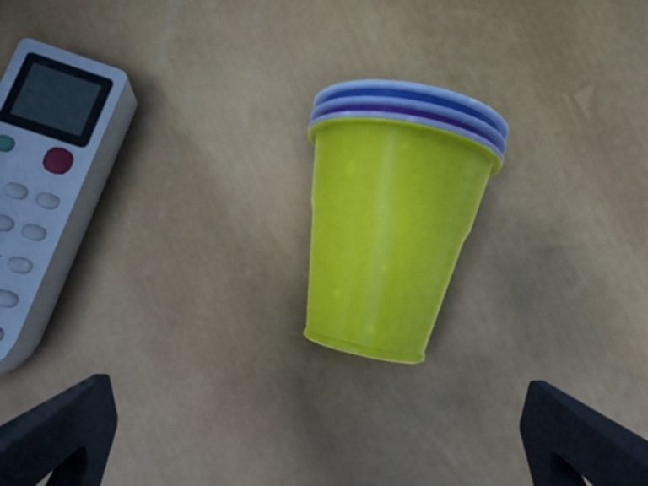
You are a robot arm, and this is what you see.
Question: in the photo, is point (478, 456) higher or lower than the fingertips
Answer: Point (478, 456) is lower in the photo.

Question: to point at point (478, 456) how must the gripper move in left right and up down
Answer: I'd say 6.6cm to the right and 9.6cm down.

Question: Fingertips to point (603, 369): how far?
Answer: 17.9cm from the fingertips.

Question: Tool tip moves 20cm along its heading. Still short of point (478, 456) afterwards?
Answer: no

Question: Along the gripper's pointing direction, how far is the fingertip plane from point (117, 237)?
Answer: 10.1cm along the approach axis.

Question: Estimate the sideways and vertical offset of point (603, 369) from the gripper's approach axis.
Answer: Shift 12.8cm to the right and 7.4cm down.

